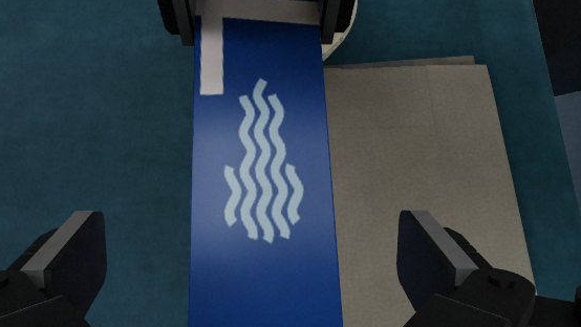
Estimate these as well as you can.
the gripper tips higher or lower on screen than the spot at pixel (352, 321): Higher
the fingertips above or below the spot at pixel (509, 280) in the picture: Above
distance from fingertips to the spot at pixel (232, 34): 9.3 cm
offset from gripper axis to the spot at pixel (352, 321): Right: 6.3 cm, down: 12.9 cm
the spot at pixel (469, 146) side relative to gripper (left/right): Right
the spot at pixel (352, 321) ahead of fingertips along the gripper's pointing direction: 15.1 cm
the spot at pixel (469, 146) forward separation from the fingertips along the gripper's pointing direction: 21.1 cm
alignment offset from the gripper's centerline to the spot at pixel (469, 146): Right: 15.6 cm, down: 2.8 cm
